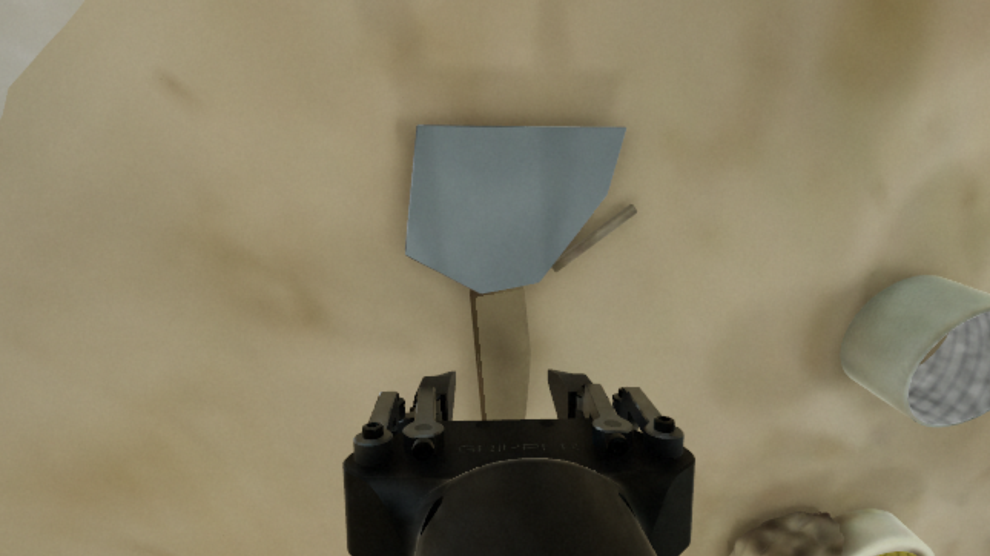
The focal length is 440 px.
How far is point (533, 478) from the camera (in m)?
0.083
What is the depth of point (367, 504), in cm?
10.7
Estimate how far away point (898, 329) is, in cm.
25.4
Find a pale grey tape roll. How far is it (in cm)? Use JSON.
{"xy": [941, 386], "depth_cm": 28.6}
